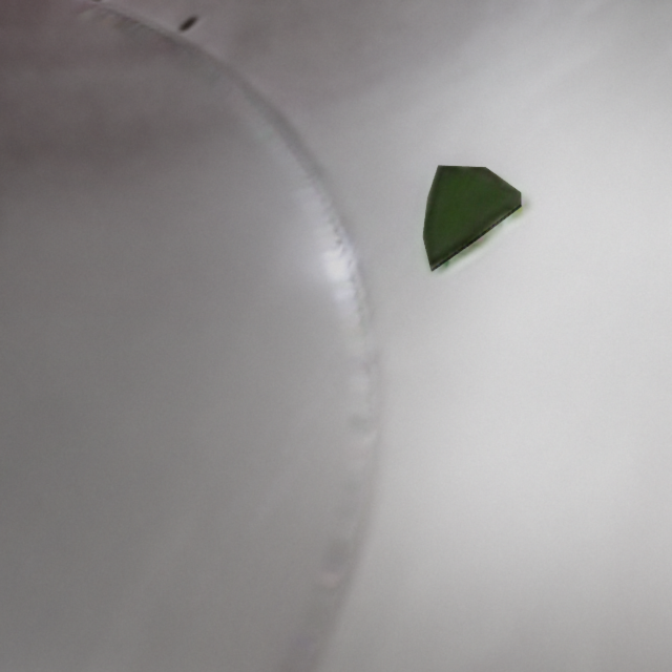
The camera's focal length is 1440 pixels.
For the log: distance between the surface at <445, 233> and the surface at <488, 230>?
0.011 meters

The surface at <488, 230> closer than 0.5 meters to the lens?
yep

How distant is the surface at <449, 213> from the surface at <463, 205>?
0.004 meters

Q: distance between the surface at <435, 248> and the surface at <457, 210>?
0.012 meters

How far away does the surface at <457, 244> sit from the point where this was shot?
0.354 meters

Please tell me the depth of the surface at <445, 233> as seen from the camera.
0.356 meters

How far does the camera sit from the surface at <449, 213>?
0.359 meters

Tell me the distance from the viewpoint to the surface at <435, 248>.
0.354 meters

